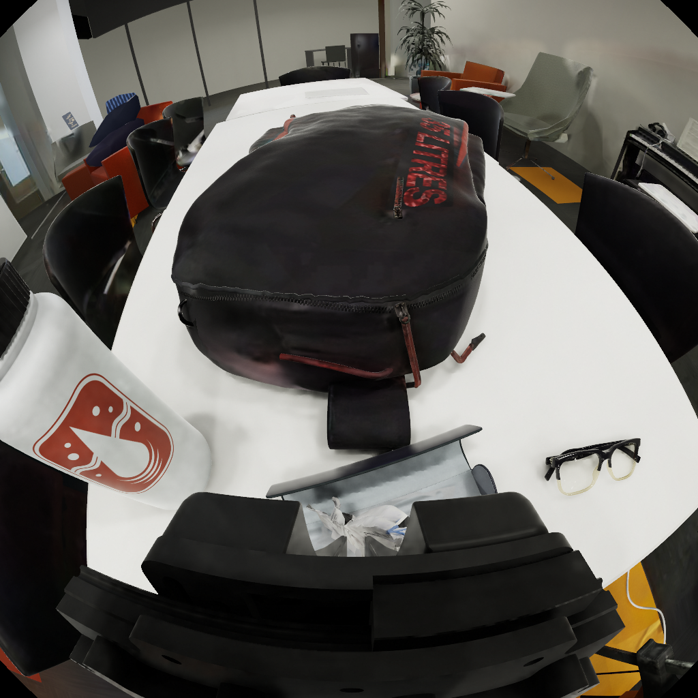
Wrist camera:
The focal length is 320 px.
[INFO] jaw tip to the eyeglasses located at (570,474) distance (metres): 0.214
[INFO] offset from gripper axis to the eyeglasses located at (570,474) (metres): right by 0.193; down by 0.042
